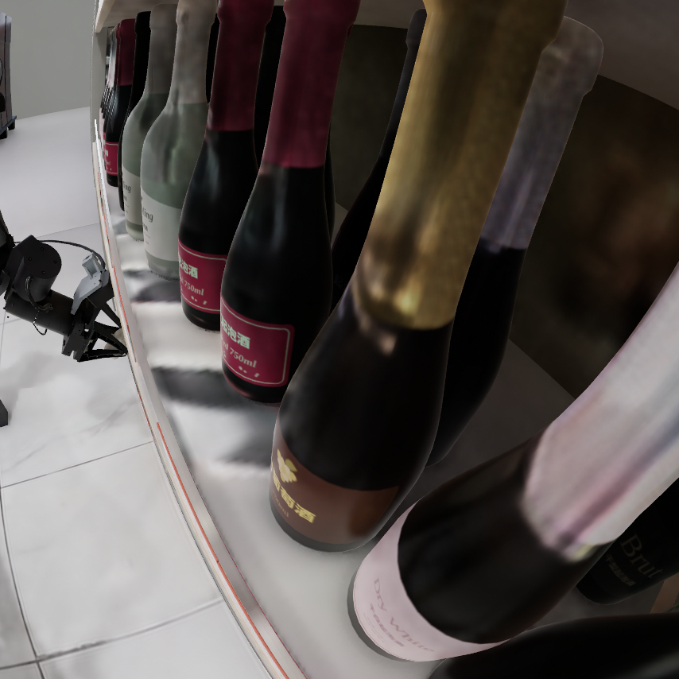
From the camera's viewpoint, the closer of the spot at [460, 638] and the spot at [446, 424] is the spot at [460, 638].
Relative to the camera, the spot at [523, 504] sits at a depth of 8.4 cm.
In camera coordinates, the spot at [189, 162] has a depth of 29.0 cm.
